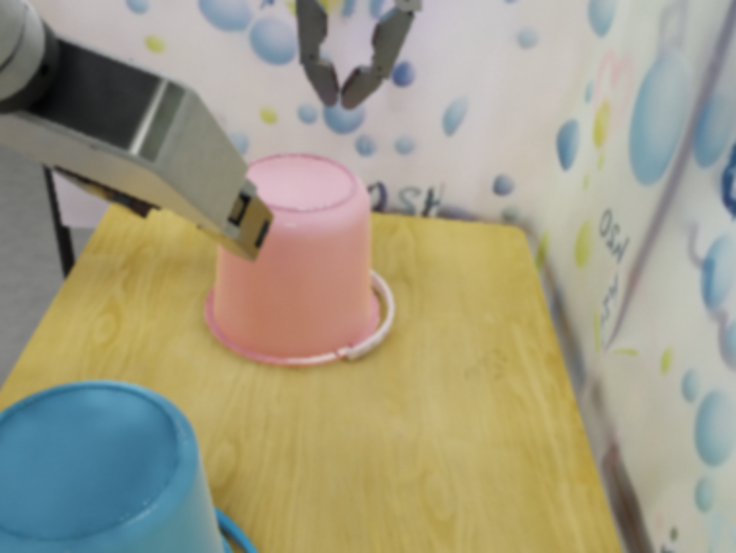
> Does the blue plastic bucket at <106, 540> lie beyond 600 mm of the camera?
No
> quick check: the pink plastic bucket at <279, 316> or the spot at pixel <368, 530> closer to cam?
The spot at pixel <368, 530>
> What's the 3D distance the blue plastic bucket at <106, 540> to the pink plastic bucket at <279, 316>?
Approx. 387 mm
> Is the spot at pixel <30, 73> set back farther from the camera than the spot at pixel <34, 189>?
No
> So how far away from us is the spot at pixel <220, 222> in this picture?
Approx. 403 mm
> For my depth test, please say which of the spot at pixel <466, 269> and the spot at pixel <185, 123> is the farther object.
The spot at pixel <466, 269>
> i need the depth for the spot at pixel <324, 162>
Approx. 846 mm
